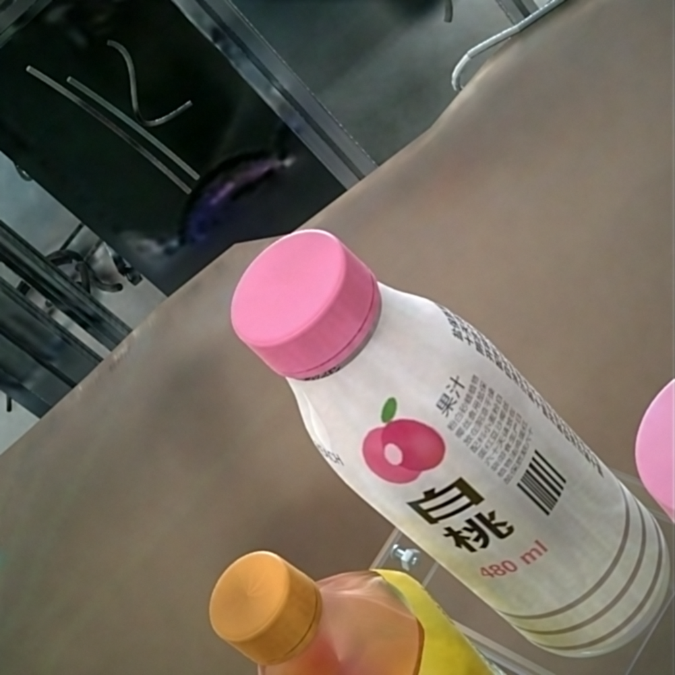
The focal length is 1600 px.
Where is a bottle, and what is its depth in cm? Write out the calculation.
Pixel: (565, 536)
Edge pixels: (422, 548), (554, 410)
Apparent span = √((554 - 422)² + (548 - 410)²) = 191 px
Real span ≈ 5.9 cm
Distance from the camera = focal length × real span / apparent span = 1600 × 5.9 / 191 = 49.4 cm
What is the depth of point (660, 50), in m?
0.931
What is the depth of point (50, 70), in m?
1.776
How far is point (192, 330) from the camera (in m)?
1.036
